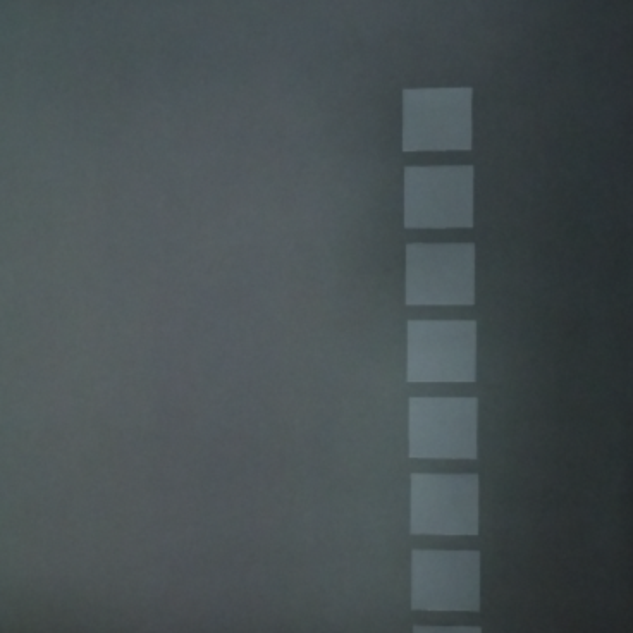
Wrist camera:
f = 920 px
please estimate depth for the dark grey power bank seen at column 312, row 167
Options: 0.09 m | 0.06 m
Answer: 0.09 m
Less than 0.05 m from the camera: is that where point column 418, row 119 is?
Options: No | Yes
Answer: No
how far is it point column 437, row 479 to the dark grey power bank seen at column 312, row 167
Options: 0.06 m | 0.03 m
Answer: 0.03 m
Point column 23, row 145 is how far from the camera?
Options: 0.09 m | 0.15 m | 0.05 m
Answer: 0.09 m
Measure point column 370, row 224 to point column 18, row 362, straight line.
Options: 0.06 m | 0.04 m
Answer: 0.04 m
What's the depth of point column 102, row 208 in this frame?
Options: 0.06 m | 0.09 m | 0.04 m
Answer: 0.09 m
